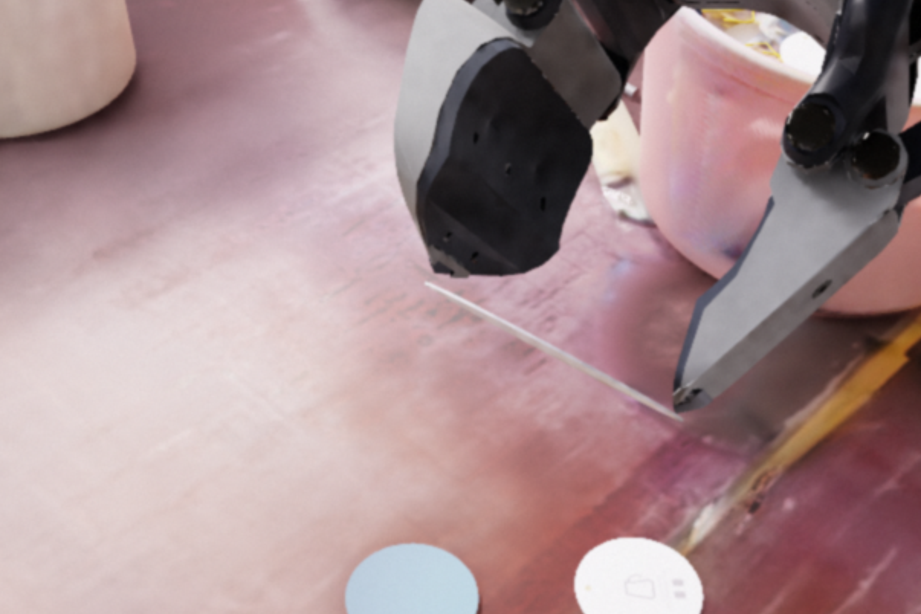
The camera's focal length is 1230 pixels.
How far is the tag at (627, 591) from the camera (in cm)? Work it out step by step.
Actual size ≈ 5.3 cm
Edges: (574, 591), (702, 591)
Size in the image = 702 − 574 = 128 px
Depth = focal length × actual size ÷ size in the image = 1230 × 5.3 ÷ 128 = 50.9 cm
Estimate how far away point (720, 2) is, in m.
0.238
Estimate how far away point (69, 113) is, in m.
0.665
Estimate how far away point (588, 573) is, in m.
0.502
